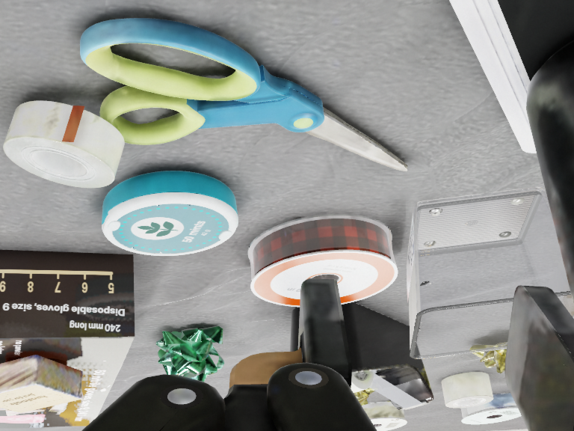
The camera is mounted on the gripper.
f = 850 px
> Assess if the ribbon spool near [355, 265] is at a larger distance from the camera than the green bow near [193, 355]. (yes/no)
No
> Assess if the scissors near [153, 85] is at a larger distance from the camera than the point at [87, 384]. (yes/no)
No
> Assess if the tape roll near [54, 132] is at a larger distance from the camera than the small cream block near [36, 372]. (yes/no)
No
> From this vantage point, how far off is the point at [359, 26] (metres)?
It's roughly 0.372 metres from the lens.
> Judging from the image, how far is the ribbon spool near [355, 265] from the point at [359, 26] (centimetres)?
The distance is about 21.4 centimetres.
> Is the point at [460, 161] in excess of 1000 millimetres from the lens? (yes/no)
No
